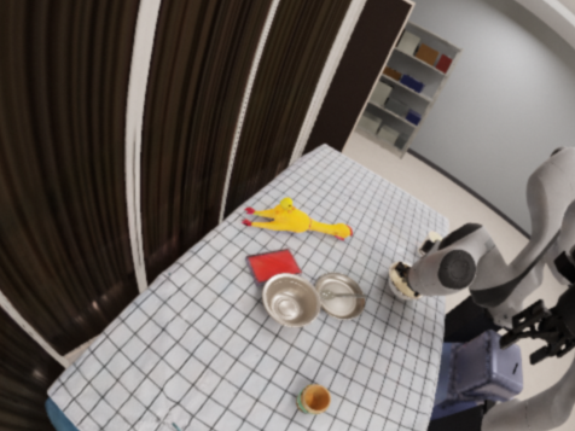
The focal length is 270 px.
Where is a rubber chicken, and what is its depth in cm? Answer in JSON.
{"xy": [291, 220], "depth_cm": 72.4}
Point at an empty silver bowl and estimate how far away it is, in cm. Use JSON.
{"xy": [295, 304], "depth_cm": 60.7}
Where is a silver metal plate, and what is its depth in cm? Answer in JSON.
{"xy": [344, 307], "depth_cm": 64.9}
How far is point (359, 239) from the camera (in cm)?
85.1
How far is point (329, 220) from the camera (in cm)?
86.8
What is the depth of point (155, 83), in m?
0.462
